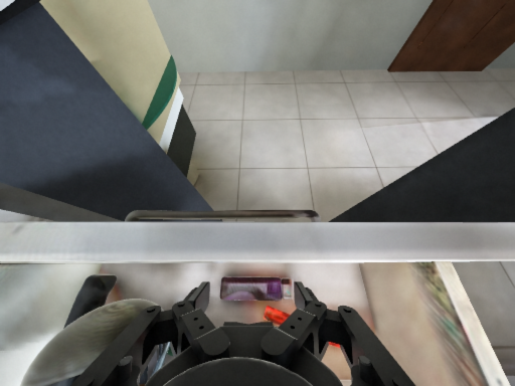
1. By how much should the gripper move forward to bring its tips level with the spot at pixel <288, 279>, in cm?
0.6cm
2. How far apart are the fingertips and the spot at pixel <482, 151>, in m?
0.337m
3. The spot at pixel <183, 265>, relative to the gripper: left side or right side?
Left
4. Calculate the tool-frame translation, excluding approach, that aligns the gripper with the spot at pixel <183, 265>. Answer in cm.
Left 8.3cm, up 1.6cm
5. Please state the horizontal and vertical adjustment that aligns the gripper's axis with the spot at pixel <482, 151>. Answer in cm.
Right 29.7cm, up 15.8cm
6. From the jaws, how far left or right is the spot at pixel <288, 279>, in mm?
Right 39mm
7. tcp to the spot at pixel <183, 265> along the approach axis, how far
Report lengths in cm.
2.2cm
